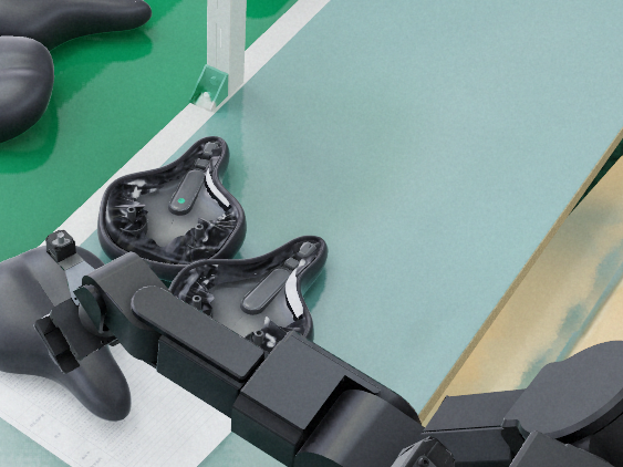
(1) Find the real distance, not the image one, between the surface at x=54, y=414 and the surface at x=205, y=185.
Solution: 1.3 feet
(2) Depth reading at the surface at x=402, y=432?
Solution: 4.9 feet
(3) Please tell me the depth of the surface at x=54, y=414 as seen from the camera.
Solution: 5.9 feet
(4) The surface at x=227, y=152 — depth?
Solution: 6.8 feet
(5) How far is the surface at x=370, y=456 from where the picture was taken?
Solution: 4.9 feet
